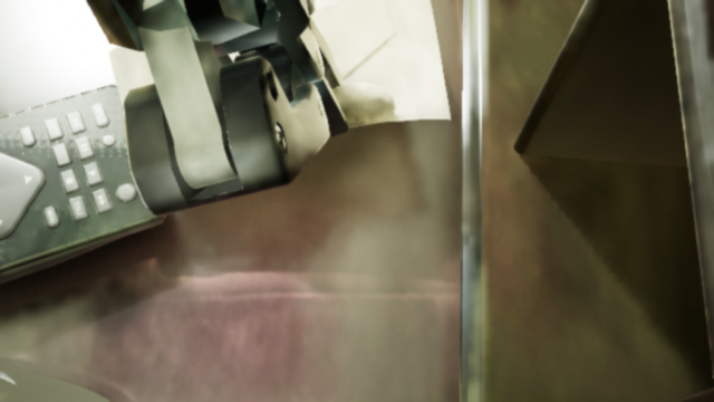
<question>pixel (x=519, y=337) further than 420 mm from cam
A) No
B) Yes</question>
<answer>A) No</answer>
<question>pixel (x=481, y=231) further than 130 mm from cam
A) Yes
B) No</question>
<answer>A) Yes</answer>
<question>pixel (x=55, y=193) further than 120 mm from cam
A) No
B) Yes</question>
<answer>B) Yes</answer>
<question>pixel (x=646, y=318) further than 400 mm from cam
A) No
B) Yes</question>
<answer>A) No</answer>
<question>pixel (x=263, y=21) further than 400 mm from cam
A) No
B) Yes</question>
<answer>A) No</answer>
<question>pixel (x=499, y=63) further than 100 mm from cam
A) No
B) Yes</question>
<answer>B) Yes</answer>
